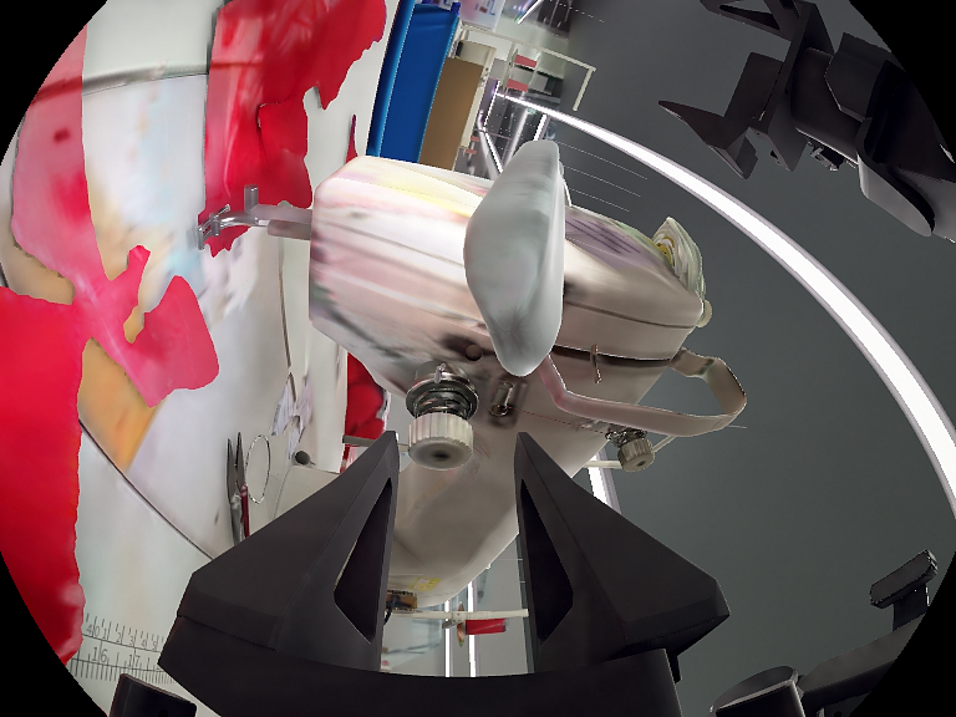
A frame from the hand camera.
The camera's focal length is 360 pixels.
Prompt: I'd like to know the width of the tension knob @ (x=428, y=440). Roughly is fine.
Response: 2 cm.

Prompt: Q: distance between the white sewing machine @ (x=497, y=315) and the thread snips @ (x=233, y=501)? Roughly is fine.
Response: 22 cm.

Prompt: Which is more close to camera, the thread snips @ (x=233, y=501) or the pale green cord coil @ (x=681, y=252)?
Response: The pale green cord coil.

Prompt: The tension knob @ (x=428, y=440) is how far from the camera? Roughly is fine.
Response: 10 cm.

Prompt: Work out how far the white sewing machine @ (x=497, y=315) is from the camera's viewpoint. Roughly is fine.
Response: 5 cm.

